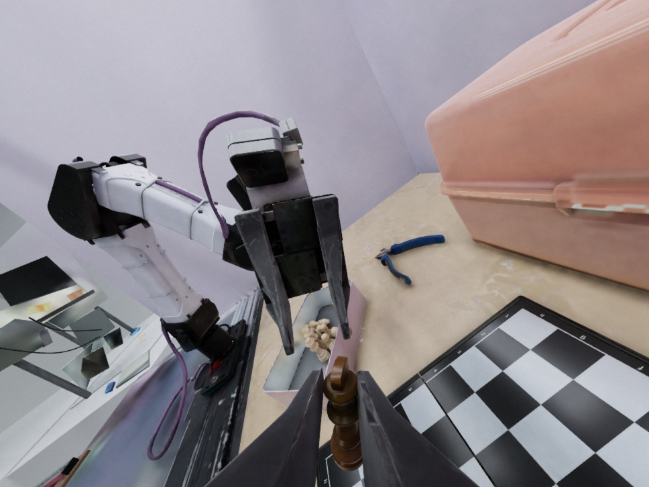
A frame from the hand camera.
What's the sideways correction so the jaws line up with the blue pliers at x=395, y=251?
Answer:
11.1 centimeters right.
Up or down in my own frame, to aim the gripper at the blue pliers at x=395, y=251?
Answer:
Down.
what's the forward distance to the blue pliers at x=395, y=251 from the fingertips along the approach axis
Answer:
Approximately 33.6 centimeters.
